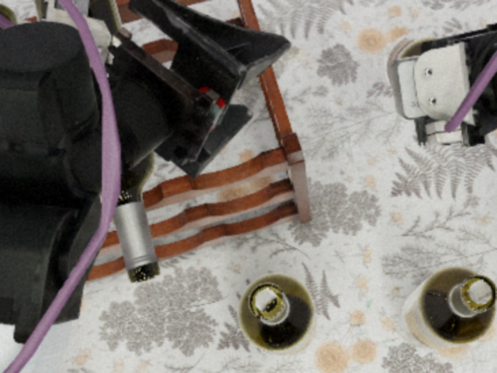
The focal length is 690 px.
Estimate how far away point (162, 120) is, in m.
0.49
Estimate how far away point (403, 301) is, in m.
0.85
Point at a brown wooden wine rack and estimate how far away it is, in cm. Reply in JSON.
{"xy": [285, 190], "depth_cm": 74.4}
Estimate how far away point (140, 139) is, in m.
0.47
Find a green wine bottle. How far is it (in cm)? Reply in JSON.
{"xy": [288, 330], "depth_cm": 64.2}
